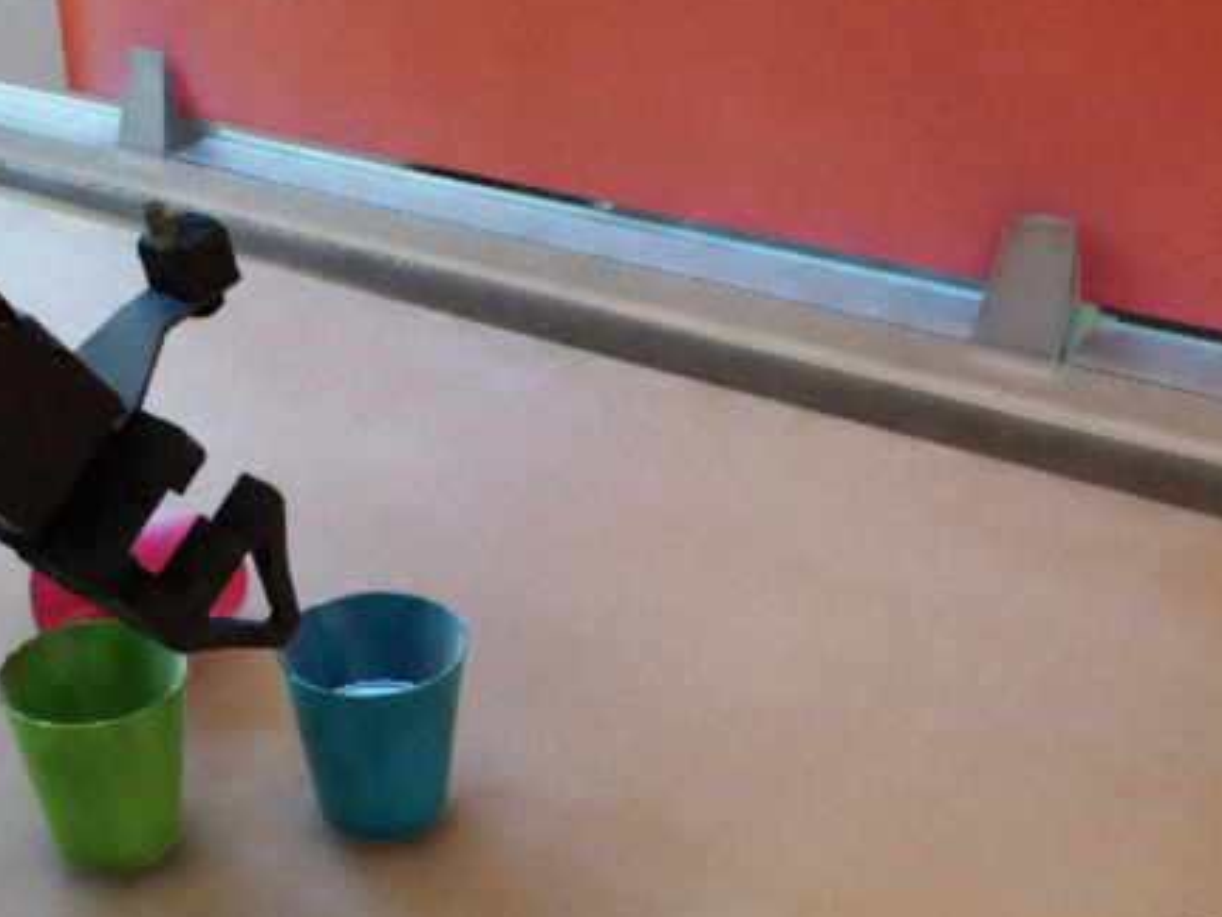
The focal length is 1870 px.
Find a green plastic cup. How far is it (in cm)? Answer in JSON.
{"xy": [117, 768], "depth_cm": 74.0}
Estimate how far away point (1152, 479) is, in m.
1.01
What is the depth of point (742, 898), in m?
0.75
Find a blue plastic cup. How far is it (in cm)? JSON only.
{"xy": [371, 669], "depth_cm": 80.8}
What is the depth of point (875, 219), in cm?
108.3
